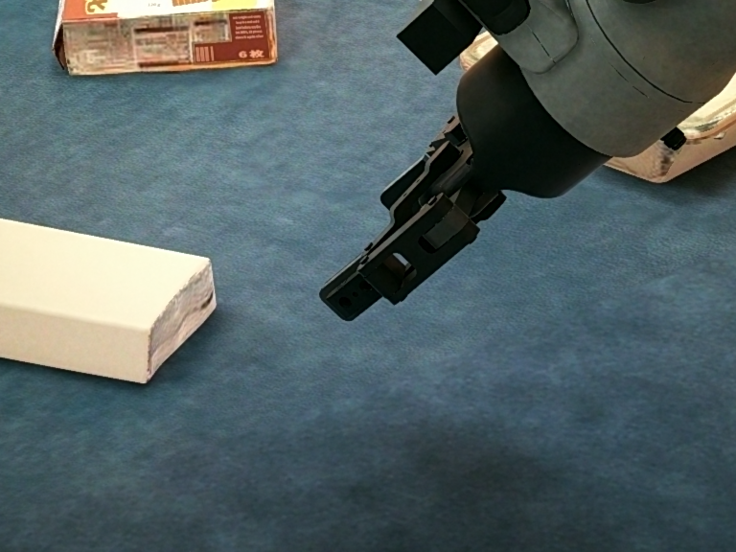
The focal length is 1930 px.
need distance the spot at pixel (440, 449) to the long white package at (26, 292)
In centimetres, please. -> 26.3 cm
need distance the spot at pixel (586, 123) to the spot at pixel (663, 105)
In centimetres, please. -> 3.4 cm
need distance the spot at pixel (8, 234) to the spot at pixel (109, 80)
In centimetres, please. -> 27.2 cm
